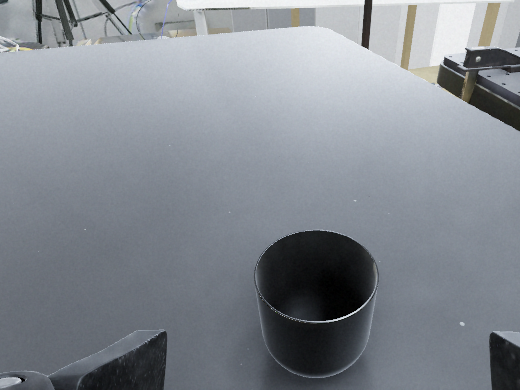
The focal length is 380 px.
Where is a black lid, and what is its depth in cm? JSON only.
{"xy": [340, 275], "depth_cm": 19.9}
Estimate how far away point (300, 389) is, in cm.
17.8
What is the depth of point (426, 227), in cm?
27.2
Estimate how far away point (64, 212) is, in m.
0.284
